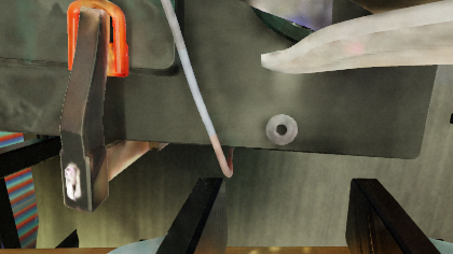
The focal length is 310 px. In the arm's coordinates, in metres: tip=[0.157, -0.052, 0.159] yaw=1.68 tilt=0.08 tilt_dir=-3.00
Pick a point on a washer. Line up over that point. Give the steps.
Washer: pixel (280, 140)
Going straight down, the gripper lands at: (276, 136)
Gap right in the image ≈ 0.003 m
Gap up in the image ≈ -0.002 m
Image right, in the arm's axes = (cos(yaw), sin(yaw)) = (cos(1.68), sin(1.68)) = (-0.109, 0.994)
Image up, in the arm's axes = (-sin(yaw), cos(yaw)) = (-0.994, -0.109)
Move = gap right * image right + gap up * image up = 0.003 * (-0.109, 0.994) + (-0.002) * (-0.994, -0.109) = (0.002, 0.003) m
New position = tip + move = (0.157, -0.052) + (0.002, 0.003) = (0.159, -0.049) m
Length of the move = sqrt(0.002^2 + 0.003^2) = 0.004 m
Lined up to begin with (within 0.02 m)? 0.004 < 0.02, so yes
